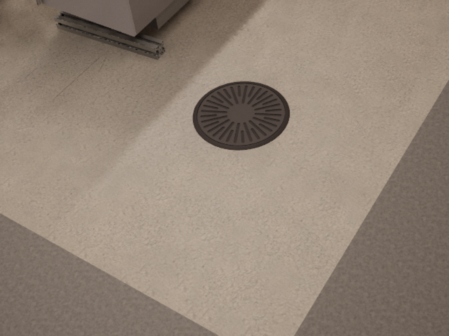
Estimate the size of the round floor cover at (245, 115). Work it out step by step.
True size ≈ 22.9 cm
Opposite edges: (193, 115), (289, 115)
Apparent size = 289 − 193 = 96 px
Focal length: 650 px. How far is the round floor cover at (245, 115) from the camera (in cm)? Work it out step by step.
Depth = focal length × true size ÷ apparent size = 650 × 22.9 ÷ 96 = 155.1 cm
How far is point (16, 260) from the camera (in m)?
1.327
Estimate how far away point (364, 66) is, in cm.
162.3
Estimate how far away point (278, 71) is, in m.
1.635
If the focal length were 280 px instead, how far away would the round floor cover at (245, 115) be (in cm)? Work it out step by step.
Depth = focal length × true size ÷ apparent size = 280 × 22.9 ÷ 96 = 66.8 cm
